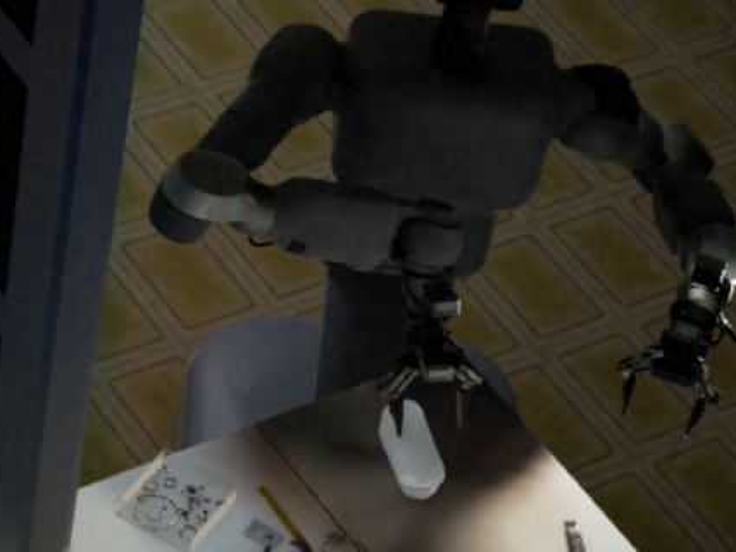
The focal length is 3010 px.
I want to know how far the small plastic bag at pixel (254, 532) is from the camera. No need to be exact. 4.2 m, roughly.
How far are the small plastic bag at pixel (254, 532) and the surface at (683, 302) from each other? No need to be exact. Approximately 0.7 m.
Give me the range from the camera to the white glasses case at pixel (421, 476). No need to be exact. About 4.3 m.
What's the straight distance from the white glasses case at pixel (421, 476) over to the yellow flat stick at pixel (283, 518)? No need to be exact. Somewhere around 0.2 m.
Calculate the distance from the surface at (643, 130) to the clear tray at pixel (199, 478). No need to be exact. I get 0.8 m.
